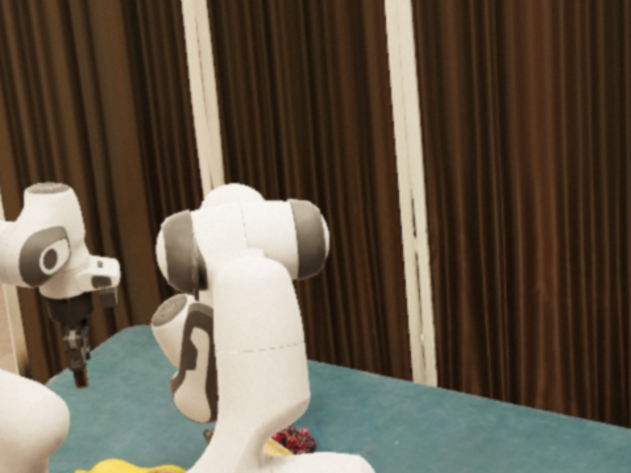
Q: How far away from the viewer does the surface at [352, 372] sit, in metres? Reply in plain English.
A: About 2.80 metres.
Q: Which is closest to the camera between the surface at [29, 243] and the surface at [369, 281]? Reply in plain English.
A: The closer one is the surface at [29, 243].
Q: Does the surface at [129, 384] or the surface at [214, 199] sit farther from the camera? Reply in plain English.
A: The surface at [129, 384], it's more distant.
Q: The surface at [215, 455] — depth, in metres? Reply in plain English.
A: The depth is 1.81 metres.
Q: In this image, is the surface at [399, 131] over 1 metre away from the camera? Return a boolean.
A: true
